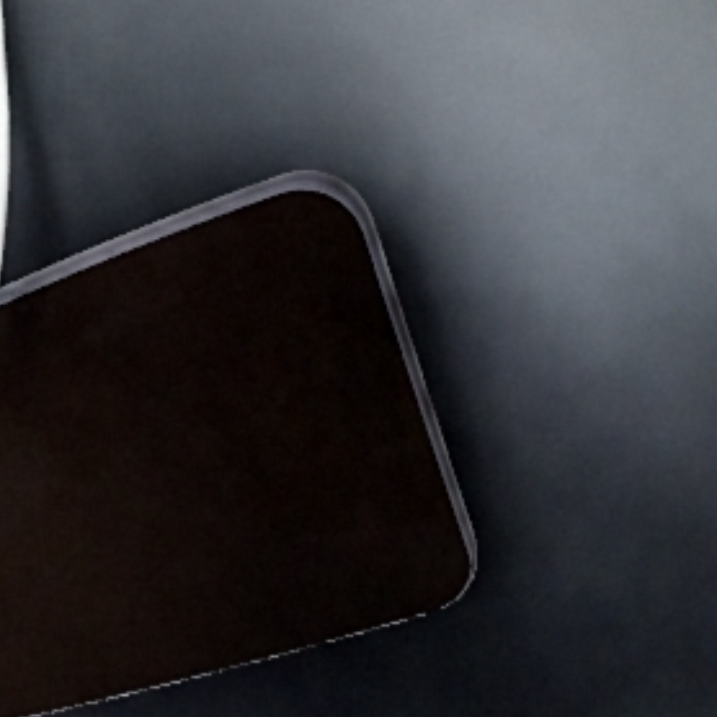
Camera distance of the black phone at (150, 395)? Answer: 4.8 in
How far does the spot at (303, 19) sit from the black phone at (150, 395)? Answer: 2.3 in
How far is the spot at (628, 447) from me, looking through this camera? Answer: 5.4 in
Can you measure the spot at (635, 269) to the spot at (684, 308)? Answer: 0.4 in
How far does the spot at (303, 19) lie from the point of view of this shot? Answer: 4.5 in
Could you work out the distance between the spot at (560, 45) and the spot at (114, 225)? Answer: 2.8 in
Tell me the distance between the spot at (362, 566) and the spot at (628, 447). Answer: 1.9 in
